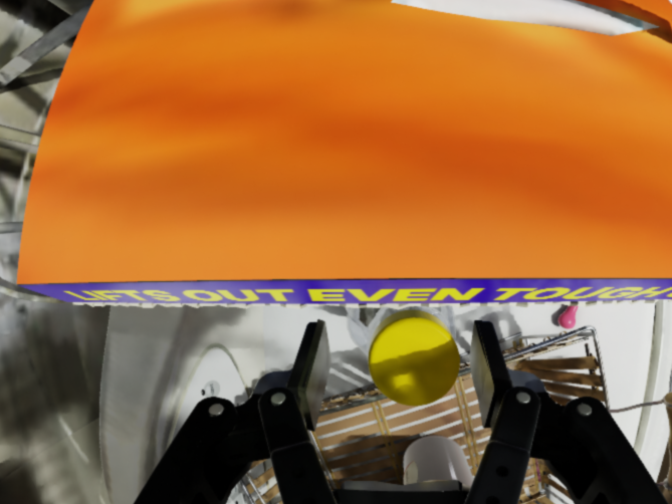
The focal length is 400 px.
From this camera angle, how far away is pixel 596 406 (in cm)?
9.1

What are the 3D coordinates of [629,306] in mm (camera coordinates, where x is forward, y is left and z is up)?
(338, -310, -53)

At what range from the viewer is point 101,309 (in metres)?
0.663

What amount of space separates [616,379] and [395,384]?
356 mm

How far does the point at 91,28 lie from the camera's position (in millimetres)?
108

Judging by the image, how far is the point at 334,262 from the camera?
0.079 meters

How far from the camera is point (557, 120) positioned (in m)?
0.078

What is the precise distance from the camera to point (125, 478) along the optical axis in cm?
26.8

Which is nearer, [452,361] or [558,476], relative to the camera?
[558,476]

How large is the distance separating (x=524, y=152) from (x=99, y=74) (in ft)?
0.400

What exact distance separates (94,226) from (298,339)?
1.033ft

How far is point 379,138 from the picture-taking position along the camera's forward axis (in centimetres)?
8.3

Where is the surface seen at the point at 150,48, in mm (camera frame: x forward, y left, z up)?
(99, 56, 60)

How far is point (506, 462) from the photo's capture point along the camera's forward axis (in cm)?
7.7

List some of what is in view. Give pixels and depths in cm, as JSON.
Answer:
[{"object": "brown basket", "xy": [362, 402], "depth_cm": 28.9}, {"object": "orange box", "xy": [187, 133], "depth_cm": 9.1}]

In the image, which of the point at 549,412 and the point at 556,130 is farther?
the point at 549,412

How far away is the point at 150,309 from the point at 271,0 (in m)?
0.291
